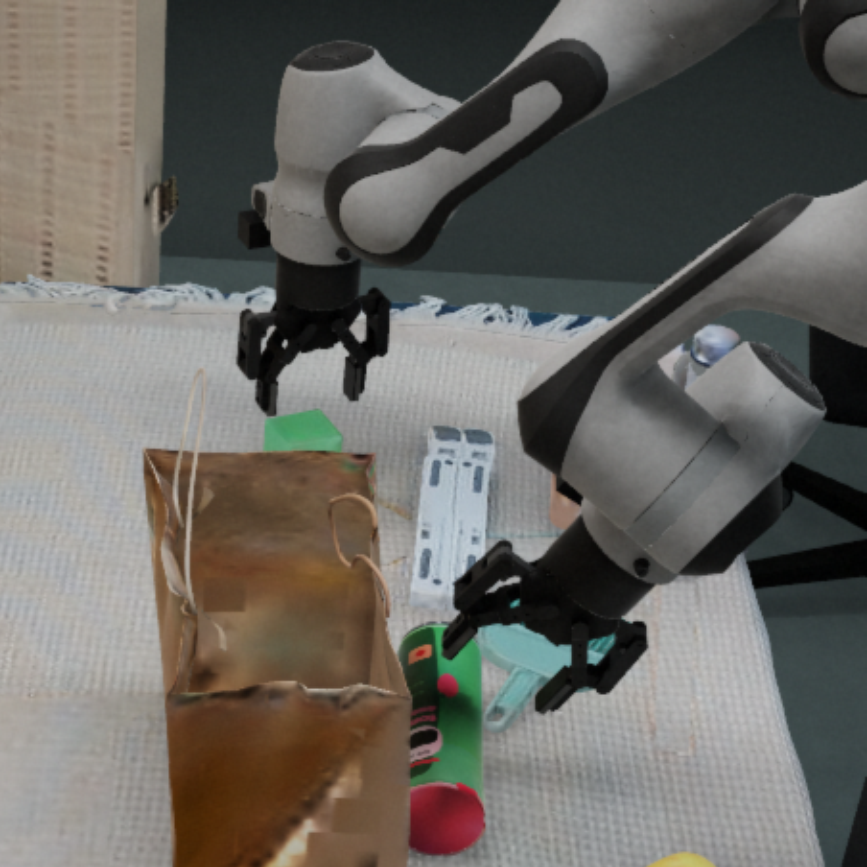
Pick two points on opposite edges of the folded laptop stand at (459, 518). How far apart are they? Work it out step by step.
Actual size ≈ 6.1 cm
Opposite edges: (418, 514), (485, 521)
Size in pixels = √((485 - 418)² + (521 - 514)²) = 67 px
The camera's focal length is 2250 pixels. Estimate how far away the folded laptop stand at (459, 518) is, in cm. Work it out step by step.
Depth = focal length × actual size / size in pixels = 2250 × 6.1 / 67 = 204.9 cm
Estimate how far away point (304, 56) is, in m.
1.86
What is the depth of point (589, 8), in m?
1.70
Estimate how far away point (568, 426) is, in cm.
146.0
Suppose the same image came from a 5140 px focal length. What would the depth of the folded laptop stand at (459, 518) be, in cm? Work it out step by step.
Depth = focal length × actual size / size in pixels = 5140 × 6.1 / 67 = 468.0 cm
